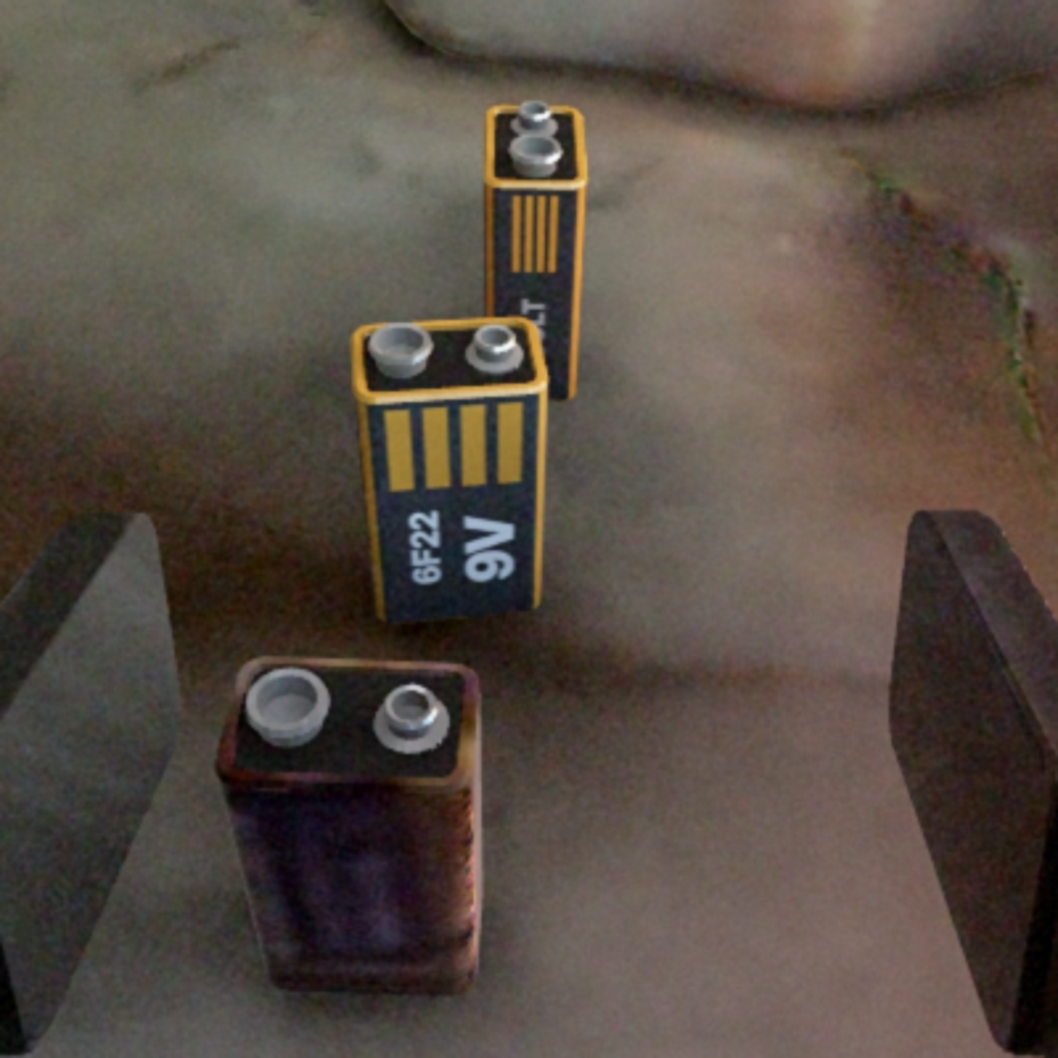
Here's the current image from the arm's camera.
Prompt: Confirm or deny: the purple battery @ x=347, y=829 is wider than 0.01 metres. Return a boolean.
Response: true

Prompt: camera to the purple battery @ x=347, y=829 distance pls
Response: approximately 14 centimetres

